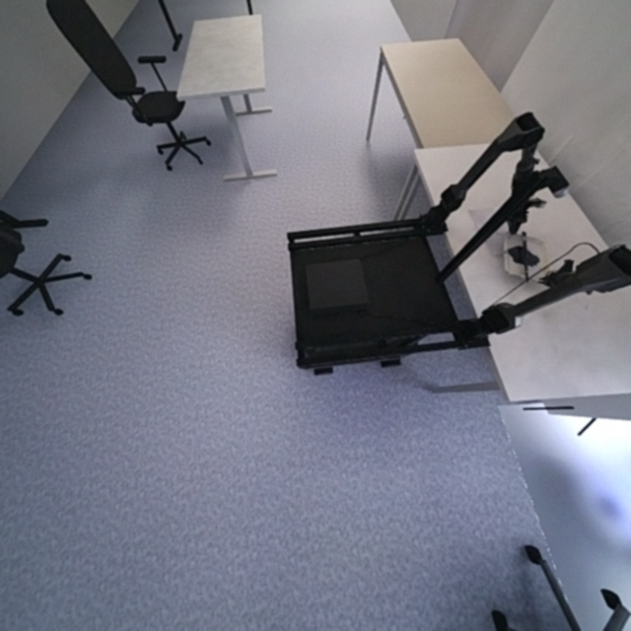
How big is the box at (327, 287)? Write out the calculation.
Real size ≈ 25.9 cm
Edge pixels: (307, 290), (365, 283)
Apparent size = √((365 - 307)² + (290 - 283)²) = 58 px
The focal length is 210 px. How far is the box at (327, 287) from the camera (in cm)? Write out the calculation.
Depth = focal length × real size / apparent size = 210 × 25.9 / 58 = 93.8 cm
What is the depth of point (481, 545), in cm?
117.4
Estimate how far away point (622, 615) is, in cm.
99.6
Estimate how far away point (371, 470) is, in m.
1.320
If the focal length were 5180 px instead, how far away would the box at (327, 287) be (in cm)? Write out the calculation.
Depth = focal length × real size / apparent size = 5180 × 25.9 / 58 = 2313.1 cm
